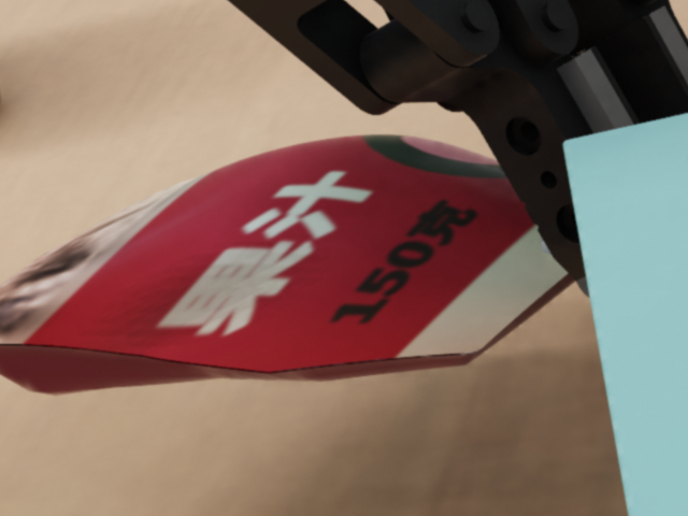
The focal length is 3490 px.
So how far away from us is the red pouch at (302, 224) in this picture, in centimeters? 59.0 cm
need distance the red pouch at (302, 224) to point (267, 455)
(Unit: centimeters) 7.5 cm
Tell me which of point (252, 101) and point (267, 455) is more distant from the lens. Point (252, 101)
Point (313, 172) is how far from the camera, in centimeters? 60.1 cm
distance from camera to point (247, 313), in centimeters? 58.0 cm
